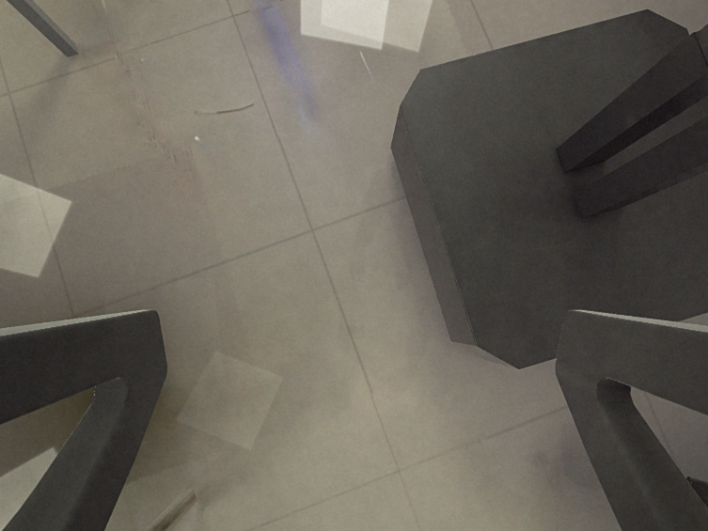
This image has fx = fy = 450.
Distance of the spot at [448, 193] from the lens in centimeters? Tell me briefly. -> The spot at [448, 193] sits about 84.6 cm away.
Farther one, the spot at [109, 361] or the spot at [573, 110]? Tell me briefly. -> The spot at [573, 110] is the farther one.
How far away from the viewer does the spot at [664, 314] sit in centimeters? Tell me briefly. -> The depth is 81.9 cm.
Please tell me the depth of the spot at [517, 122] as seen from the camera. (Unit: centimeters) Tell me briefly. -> 86.5 cm.
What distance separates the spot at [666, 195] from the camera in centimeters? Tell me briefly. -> Estimated at 84.8 cm.
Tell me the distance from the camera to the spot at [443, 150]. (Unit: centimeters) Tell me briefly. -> The camera is 85.7 cm from the spot at [443, 150].
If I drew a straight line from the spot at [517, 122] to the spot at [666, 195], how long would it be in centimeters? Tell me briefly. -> It comes to 31.4 cm.
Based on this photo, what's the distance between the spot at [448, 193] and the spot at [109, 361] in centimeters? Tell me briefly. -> ~82.1 cm
